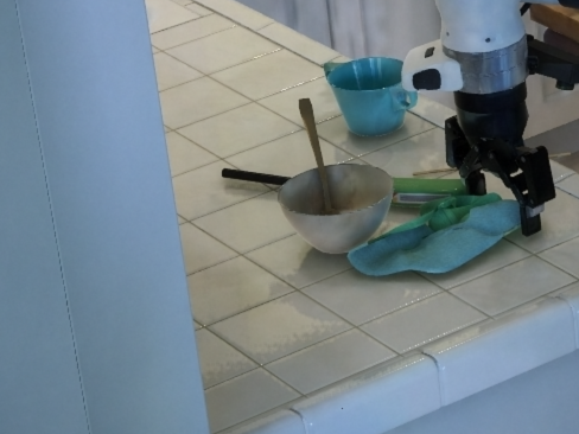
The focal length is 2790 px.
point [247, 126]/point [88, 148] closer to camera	point [88, 148]
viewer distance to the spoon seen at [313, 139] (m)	3.02
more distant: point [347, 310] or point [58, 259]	point [347, 310]
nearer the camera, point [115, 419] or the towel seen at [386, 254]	point [115, 419]
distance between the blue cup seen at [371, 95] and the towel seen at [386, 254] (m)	0.31
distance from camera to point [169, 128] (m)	3.30
